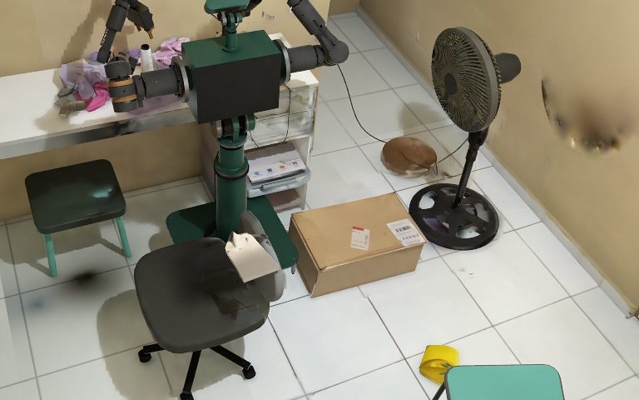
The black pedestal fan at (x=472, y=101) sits 2.95 m from the camera.
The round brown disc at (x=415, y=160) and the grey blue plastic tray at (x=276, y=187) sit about 0.97 m from each other.
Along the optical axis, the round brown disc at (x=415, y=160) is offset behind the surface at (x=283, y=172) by 0.56 m.
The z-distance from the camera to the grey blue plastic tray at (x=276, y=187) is 3.34 m.
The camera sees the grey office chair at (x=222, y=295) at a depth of 2.71 m.
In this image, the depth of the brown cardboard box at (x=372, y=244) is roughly 3.28 m.
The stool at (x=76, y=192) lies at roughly 3.13 m from the camera.
